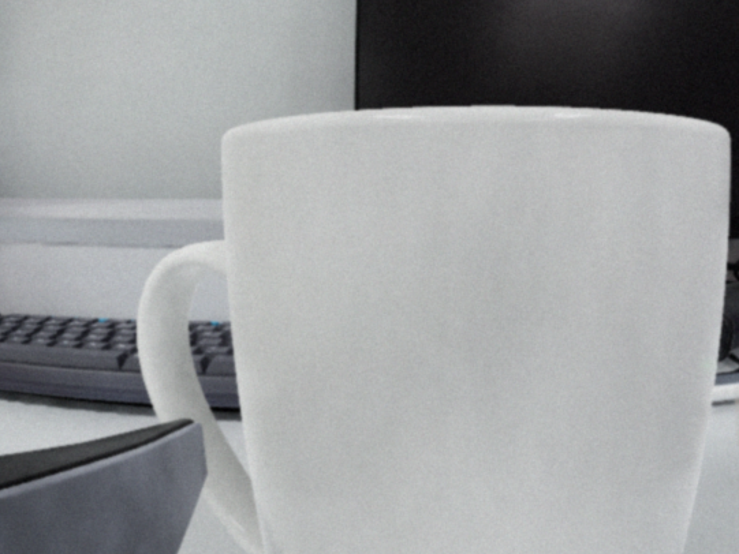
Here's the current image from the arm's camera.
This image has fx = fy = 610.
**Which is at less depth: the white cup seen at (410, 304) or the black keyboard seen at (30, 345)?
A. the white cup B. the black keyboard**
A.

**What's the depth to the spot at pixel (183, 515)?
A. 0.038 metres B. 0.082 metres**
B.

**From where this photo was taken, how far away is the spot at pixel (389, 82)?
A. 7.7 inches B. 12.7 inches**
B.

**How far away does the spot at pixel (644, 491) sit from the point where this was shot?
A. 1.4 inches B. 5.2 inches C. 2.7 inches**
C.

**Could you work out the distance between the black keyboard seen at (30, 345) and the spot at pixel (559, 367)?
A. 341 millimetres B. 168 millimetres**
A.

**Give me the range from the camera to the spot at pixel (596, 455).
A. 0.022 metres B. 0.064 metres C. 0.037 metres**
B.

